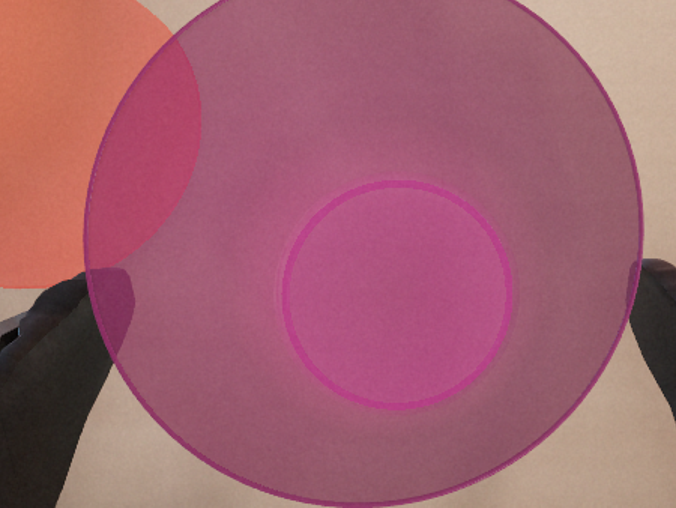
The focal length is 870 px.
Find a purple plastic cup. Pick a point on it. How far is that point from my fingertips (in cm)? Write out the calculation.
Where the fingertips would meet: pixel (382, 306), depth ≈ 14.0 cm
Purple plastic cup: pixel (473, 260), depth ≈ 20.2 cm
Forward = object depth - fingertip depth = 20.2 - 14.0 = 6.2 cm
Right of the fingertips ≈ 1.7 cm
Down from the fingertips ≈ -0.6 cm
Straight-line distance = √(forward² + right² + down²) = √(6.2² + 1.7² + (-0.6)²) = 6.5 cm
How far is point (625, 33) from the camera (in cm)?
21.4
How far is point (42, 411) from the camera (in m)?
0.114
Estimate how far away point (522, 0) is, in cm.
21.5
